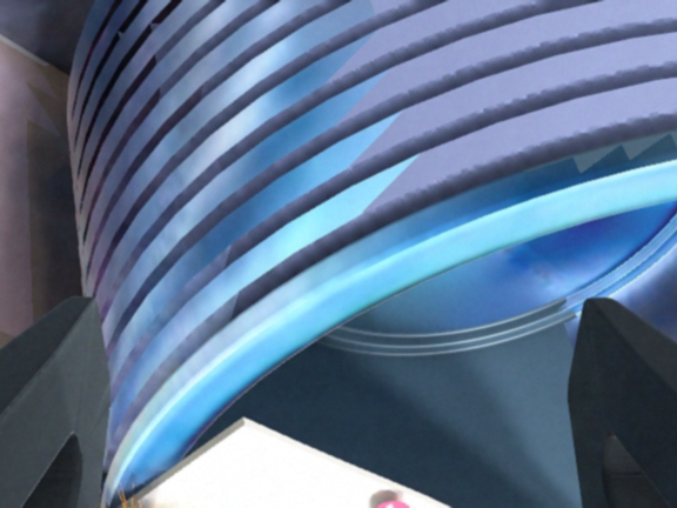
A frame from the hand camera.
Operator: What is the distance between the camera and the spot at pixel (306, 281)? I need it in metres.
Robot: About 0.392m
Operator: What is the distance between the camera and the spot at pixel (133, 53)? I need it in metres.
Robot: About 0.563m
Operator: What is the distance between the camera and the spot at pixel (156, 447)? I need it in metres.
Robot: About 0.448m
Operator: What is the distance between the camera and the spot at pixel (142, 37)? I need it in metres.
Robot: About 0.555m
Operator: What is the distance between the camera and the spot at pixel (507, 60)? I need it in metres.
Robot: About 0.414m
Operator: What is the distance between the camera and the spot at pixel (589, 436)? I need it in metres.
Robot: About 0.107m
